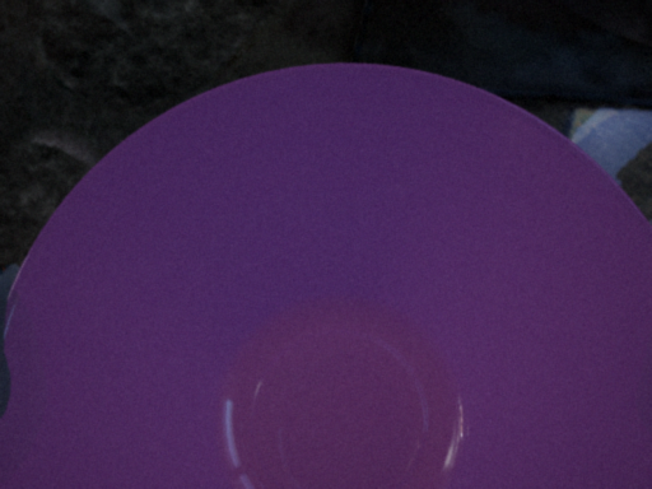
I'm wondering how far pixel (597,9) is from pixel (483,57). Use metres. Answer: 0.054 m
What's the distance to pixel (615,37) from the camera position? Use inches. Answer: 12.3 in
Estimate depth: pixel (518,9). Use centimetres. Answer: 31.9 cm
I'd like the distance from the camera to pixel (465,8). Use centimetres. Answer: 32.2 cm
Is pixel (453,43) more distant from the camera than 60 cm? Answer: No
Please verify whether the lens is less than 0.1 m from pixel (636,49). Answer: No
